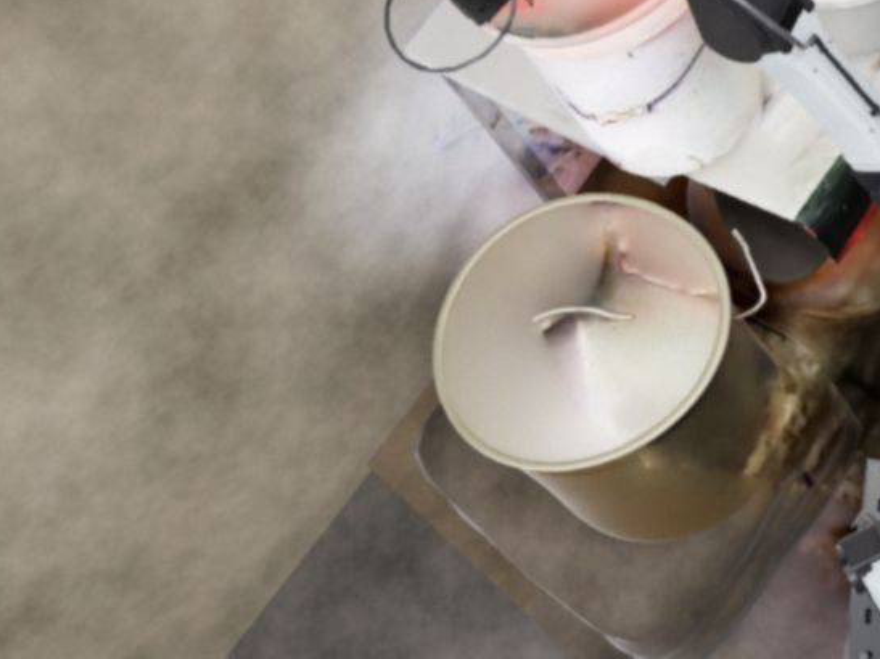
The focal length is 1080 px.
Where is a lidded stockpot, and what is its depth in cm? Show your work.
Location: (578, 280)
Edges: (448, 418), (709, 244)
Apparent size = √((709 − 448)² + (418 − 244)²) = 314 px
True size ≈ 44.6 cm
Depth = focal length × true size ÷ apparent size = 1080 × 44.6 ÷ 314 = 153.4 cm
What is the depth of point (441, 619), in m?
2.276
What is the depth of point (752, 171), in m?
1.533
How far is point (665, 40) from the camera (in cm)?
134.0
